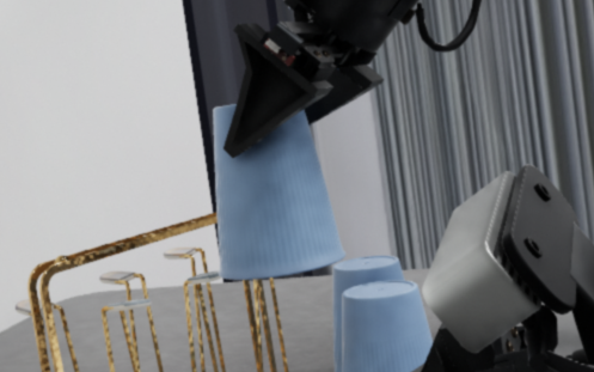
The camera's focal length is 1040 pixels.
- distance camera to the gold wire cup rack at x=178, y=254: 0.830 m
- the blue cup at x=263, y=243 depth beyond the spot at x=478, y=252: 0.380 m
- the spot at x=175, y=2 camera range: 2.035 m
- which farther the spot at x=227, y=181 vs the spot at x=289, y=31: the spot at x=227, y=181
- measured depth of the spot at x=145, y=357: 1.097 m
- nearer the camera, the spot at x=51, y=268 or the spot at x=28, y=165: the spot at x=51, y=268
